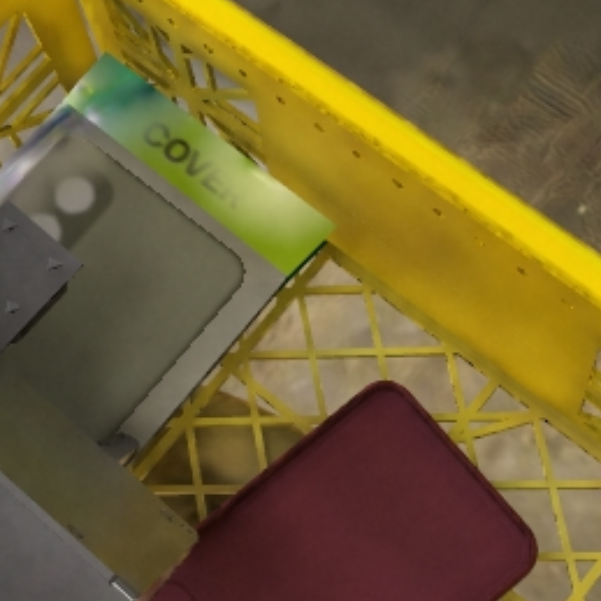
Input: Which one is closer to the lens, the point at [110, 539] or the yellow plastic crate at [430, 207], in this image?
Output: The point at [110, 539] is in front.
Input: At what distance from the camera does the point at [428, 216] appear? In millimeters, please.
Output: It's roughly 482 mm from the lens.
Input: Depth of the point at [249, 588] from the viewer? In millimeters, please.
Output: It's 533 mm away.
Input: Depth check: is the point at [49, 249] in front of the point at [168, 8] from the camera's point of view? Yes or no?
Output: Yes
